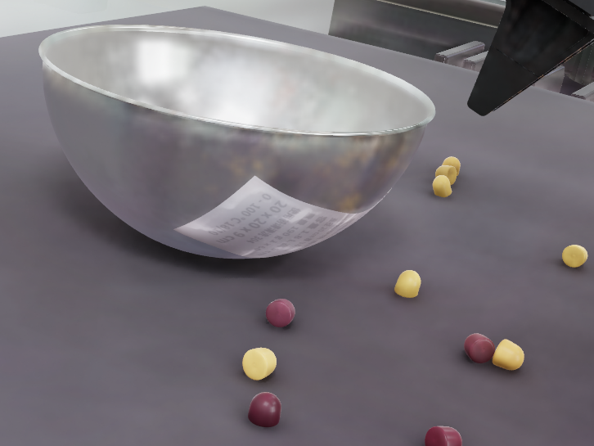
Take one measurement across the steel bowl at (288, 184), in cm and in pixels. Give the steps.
True size ≈ 17.7 cm
Opposite edges: (50, 117), (402, 173)
Size in the image = √((402 - 50)² + (173 - 117)²) = 356 px
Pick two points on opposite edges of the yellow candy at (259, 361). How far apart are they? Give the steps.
True size ≈ 1.5 cm
Opposite edges: (243, 370), (274, 355)
Size in the image = √((274 - 243)² + (370 - 355)²) = 34 px
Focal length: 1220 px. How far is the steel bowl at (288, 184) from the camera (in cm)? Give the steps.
Depth = focal length · true size / size in the image = 1220 · 17.7 / 356 = 60.7 cm
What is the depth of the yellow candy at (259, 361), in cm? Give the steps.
Depth = focal length · true size / size in the image = 1220 · 1.5 / 34 = 53.8 cm
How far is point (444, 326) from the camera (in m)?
0.610
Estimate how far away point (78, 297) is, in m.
0.580
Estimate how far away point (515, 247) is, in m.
0.740
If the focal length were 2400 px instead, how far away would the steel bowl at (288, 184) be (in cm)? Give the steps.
Depth = focal length · true size / size in the image = 2400 · 17.7 / 356 = 119.3 cm
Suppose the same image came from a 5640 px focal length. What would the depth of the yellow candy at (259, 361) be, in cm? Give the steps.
Depth = focal length · true size / size in the image = 5640 · 1.5 / 34 = 248.8 cm
